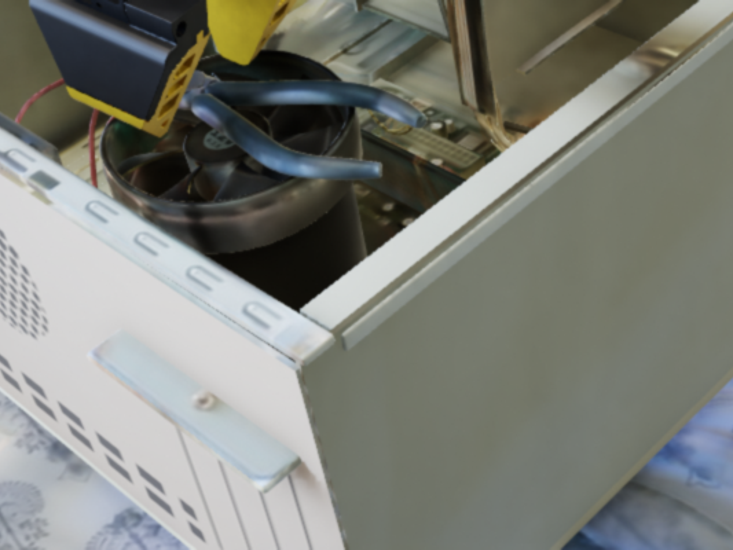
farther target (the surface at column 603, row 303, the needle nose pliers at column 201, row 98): needle nose pliers at column 201, row 98
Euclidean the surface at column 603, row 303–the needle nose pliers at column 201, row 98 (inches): 7
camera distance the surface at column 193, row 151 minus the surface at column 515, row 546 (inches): 3
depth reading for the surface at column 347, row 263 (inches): 22
